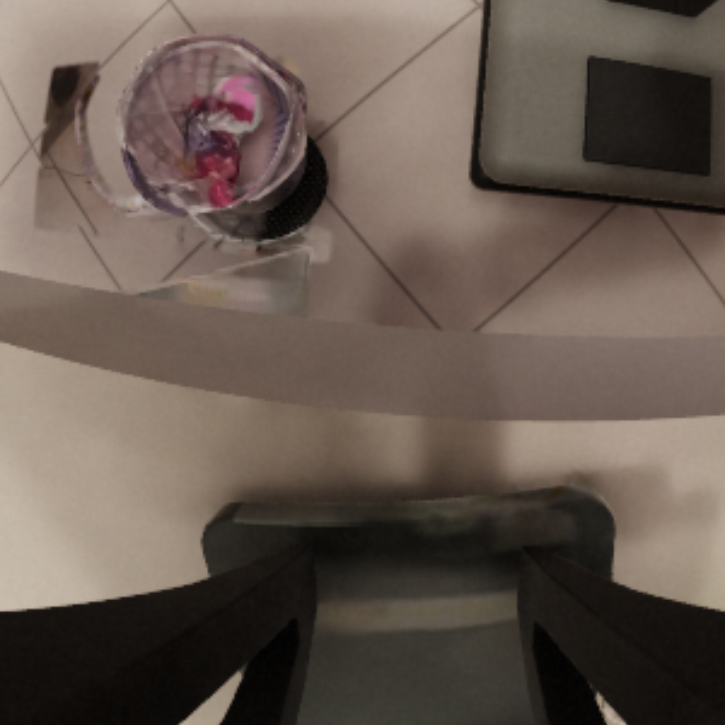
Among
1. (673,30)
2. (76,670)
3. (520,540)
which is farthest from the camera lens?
(673,30)

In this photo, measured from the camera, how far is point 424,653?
97 mm

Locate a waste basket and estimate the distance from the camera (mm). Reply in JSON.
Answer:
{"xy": [235, 112], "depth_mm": 670}

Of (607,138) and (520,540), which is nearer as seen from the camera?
(520,540)

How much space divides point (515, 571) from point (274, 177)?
60.0cm

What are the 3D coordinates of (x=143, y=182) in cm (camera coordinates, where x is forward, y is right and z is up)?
(66.0, -30.4, 22.6)

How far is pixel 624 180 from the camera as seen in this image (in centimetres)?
63.2

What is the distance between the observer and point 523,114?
2.038ft

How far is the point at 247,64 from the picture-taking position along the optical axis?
2.009ft

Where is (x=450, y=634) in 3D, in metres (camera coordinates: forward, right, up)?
(0.095, 0.015, -0.053)

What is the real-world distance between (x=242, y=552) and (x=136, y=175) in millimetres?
683

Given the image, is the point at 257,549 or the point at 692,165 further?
the point at 692,165

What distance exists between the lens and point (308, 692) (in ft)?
0.34

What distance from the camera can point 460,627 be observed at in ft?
0.31

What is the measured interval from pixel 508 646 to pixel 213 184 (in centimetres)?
67.0

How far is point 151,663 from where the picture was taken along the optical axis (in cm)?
3.9

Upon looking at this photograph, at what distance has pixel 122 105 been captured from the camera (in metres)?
0.61
